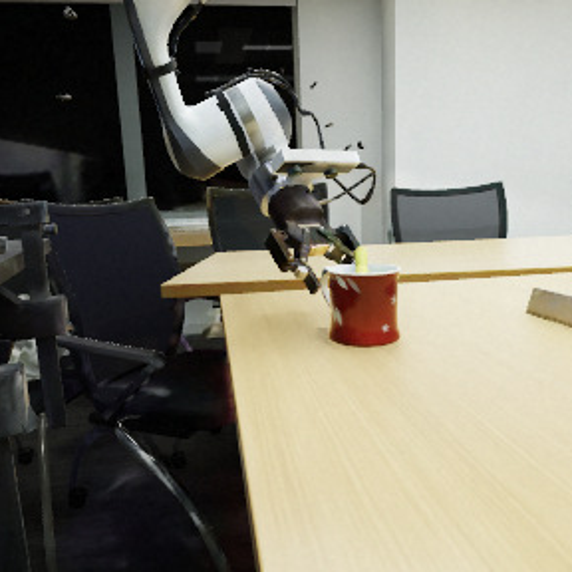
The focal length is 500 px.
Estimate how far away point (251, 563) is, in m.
1.29
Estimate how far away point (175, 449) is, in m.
1.73
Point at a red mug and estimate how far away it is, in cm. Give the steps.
Location: (370, 324)
Opposite edges: (360, 274), (360, 347)
Size in the image = 347 − 274 = 73 px
True size ≈ 8.9 cm
Distance from the camera = focal length × true size ÷ size in the image = 500 × 8.9 ÷ 73 = 61.0 cm
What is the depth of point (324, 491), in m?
0.32
